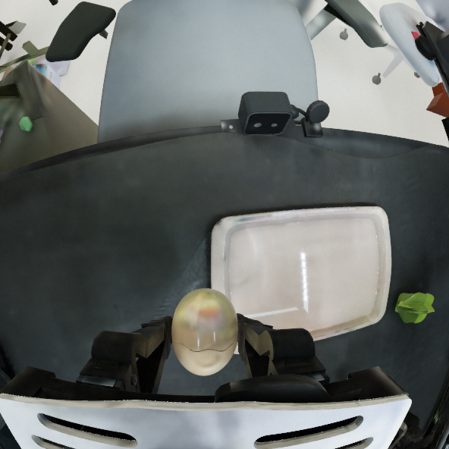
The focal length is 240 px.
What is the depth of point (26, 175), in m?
0.232
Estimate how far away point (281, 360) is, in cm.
9.0
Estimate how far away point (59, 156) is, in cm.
23.3
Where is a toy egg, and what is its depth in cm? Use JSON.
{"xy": [215, 331], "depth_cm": 13.3}
